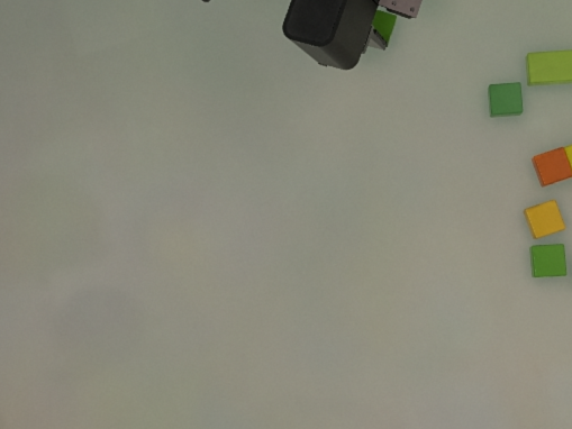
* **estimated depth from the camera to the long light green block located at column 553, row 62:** 0.95 m
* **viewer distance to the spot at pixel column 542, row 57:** 0.95 m
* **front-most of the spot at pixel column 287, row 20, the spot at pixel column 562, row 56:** The spot at pixel column 287, row 20
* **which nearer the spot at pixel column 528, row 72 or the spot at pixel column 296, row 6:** The spot at pixel column 296, row 6
